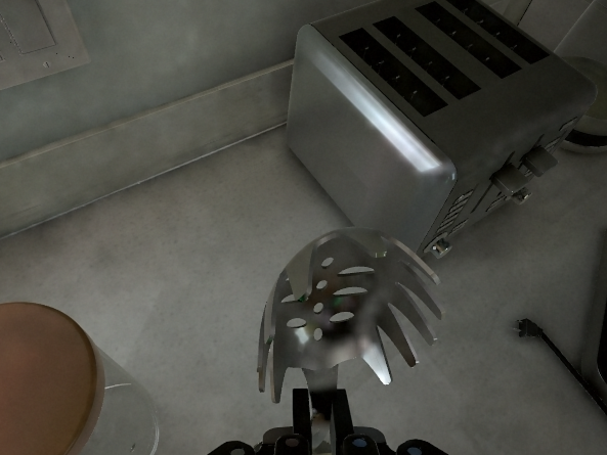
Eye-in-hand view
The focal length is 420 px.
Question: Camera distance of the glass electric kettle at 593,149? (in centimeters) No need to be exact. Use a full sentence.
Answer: From where the picture was taken, the glass electric kettle at 593,149 is about 67 cm away.

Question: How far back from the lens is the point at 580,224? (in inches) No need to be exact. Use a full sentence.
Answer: The camera sees the point at 580,224 at a depth of 24 in.

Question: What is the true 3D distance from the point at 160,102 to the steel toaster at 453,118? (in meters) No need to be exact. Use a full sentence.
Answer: A string stretched from the point at 160,102 to the steel toaster at 453,118 would measure 0.34 m.

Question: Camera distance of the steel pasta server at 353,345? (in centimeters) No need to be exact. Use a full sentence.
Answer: Seen from the camera, the steel pasta server at 353,345 lies at a depth of 18 cm.

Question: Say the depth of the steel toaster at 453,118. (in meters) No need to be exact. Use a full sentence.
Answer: From where the picture was taken, the steel toaster at 453,118 is about 0.41 m away.

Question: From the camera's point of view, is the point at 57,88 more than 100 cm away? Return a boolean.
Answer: False

